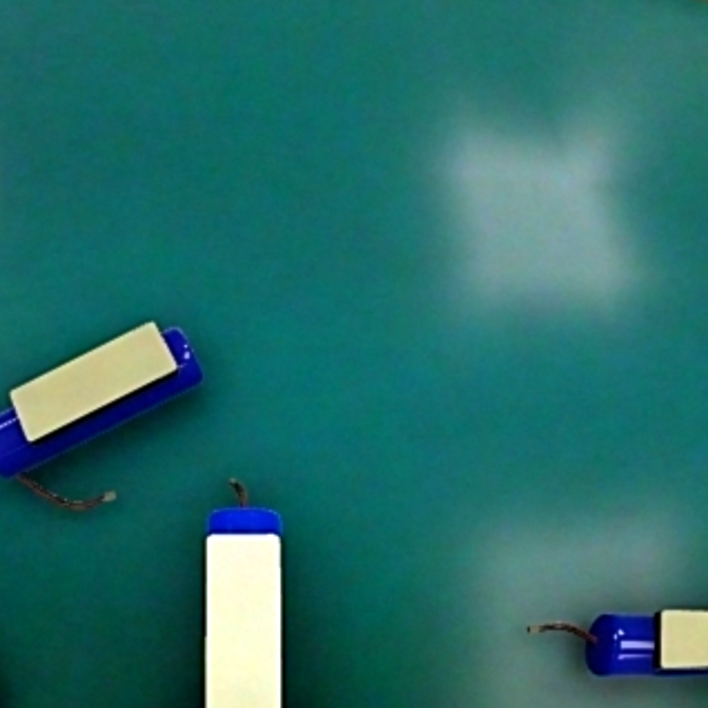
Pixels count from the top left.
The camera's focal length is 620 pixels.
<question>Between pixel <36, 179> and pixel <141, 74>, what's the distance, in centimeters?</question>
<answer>It comes to 6.7 cm.</answer>
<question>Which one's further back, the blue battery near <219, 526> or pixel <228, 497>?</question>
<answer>Pixel <228, 497> lies farther out.</answer>
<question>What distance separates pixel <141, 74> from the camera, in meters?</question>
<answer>About 0.228 m.</answer>
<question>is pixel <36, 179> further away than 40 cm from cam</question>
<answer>Nope</answer>
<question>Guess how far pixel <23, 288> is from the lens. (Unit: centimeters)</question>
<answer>It's about 18.0 cm away.</answer>
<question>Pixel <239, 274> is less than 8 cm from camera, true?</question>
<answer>Nope</answer>
